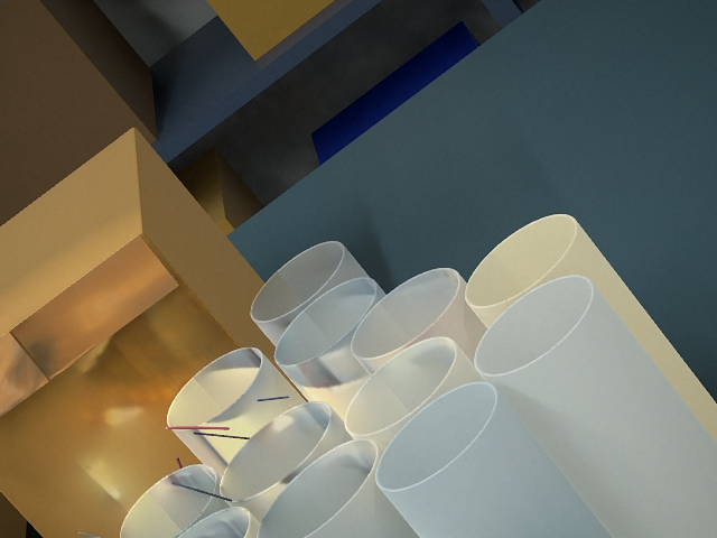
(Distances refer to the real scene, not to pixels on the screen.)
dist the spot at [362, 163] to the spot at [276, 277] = 0.64 m
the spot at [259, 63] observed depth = 3.42 m
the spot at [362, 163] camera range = 2.29 m
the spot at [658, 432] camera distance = 1.32 m
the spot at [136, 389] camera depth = 1.80 m
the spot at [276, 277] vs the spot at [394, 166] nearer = the spot at [276, 277]
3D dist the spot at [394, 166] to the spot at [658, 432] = 0.94 m
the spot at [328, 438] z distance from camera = 1.40 m
